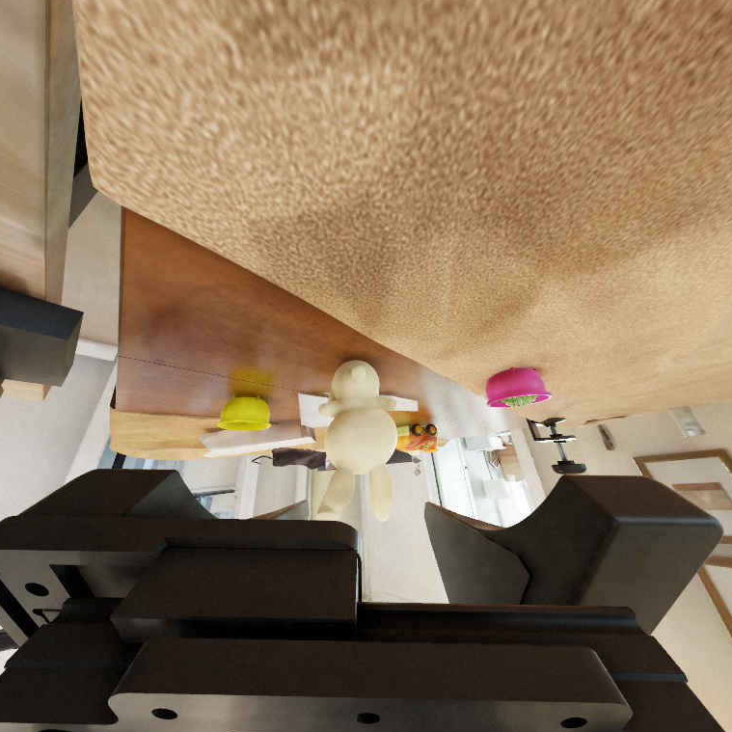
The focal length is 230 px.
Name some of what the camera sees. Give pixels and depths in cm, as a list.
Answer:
- black clamp (560, 470): 36.5 cm
- orange toy (409, 435): 53.1 cm
- pink cup (525, 382): 22.4 cm
- yellow cup (250, 410): 26.4 cm
- cream bunny figurine (362, 420): 17.9 cm

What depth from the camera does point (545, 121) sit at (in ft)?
0.22

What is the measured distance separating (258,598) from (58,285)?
0.31 metres

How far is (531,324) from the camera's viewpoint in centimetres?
16.7

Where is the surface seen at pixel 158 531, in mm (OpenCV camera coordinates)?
(-32, 25, 34)

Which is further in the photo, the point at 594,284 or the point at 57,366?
the point at 57,366

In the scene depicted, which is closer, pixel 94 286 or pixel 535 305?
pixel 535 305

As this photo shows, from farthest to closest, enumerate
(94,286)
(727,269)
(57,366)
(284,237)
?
(94,286), (57,366), (727,269), (284,237)

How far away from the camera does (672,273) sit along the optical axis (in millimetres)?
128

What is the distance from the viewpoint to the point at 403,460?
97.0 centimetres

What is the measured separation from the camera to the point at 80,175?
0.792 feet

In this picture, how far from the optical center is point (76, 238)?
2.703 feet

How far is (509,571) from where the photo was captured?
0.203 feet

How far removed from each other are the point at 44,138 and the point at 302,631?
19.3 centimetres

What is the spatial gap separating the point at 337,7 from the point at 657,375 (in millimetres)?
487

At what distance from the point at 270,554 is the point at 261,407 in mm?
271

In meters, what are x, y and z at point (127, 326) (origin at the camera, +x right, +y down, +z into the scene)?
(-0.154, -0.025, 0.145)

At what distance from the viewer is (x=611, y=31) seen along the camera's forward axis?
0.178ft
